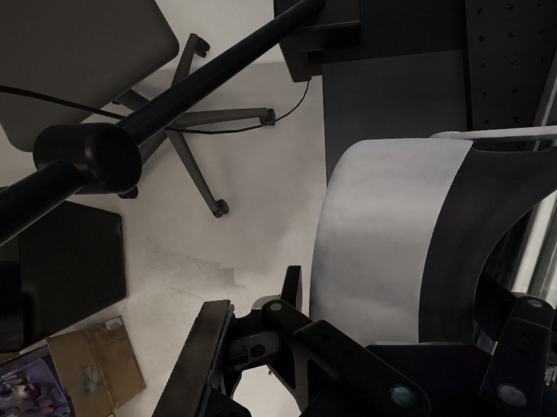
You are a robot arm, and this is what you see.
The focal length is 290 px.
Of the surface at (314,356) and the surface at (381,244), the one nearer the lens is the surface at (314,356).
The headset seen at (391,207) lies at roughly 12.1cm from the camera.
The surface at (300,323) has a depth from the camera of 10.0cm.
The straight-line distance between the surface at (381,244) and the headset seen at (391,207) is 1.7cm.
